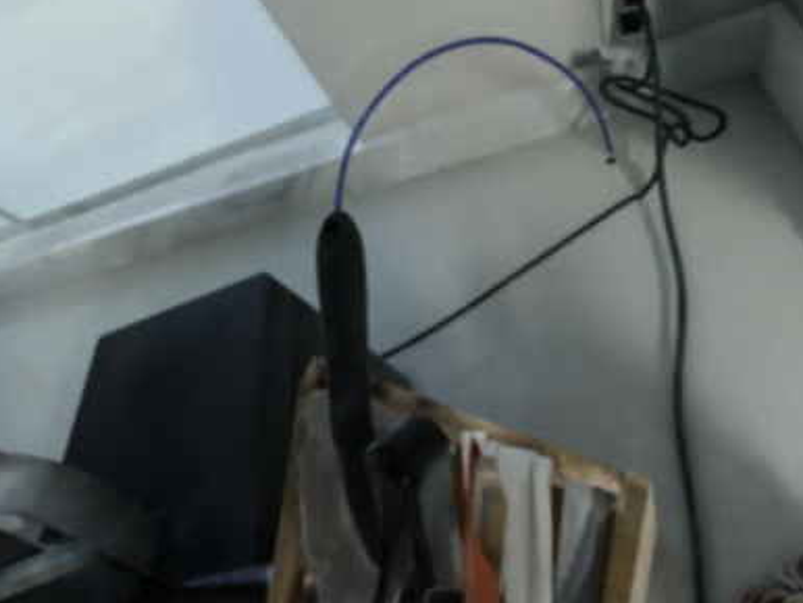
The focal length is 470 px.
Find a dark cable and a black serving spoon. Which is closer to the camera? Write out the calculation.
Dark cable: at (695, 531), depth ≈ 44.5 cm
Black serving spoon: at (344, 240), depth ≈ 24.3 cm
Compare the depths: 24.3 < 44.5
Closer: black serving spoon
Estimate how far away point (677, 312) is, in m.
0.578
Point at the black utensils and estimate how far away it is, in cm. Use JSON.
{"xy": [419, 443], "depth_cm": 18.0}
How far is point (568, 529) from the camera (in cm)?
18.8
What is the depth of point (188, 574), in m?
0.303
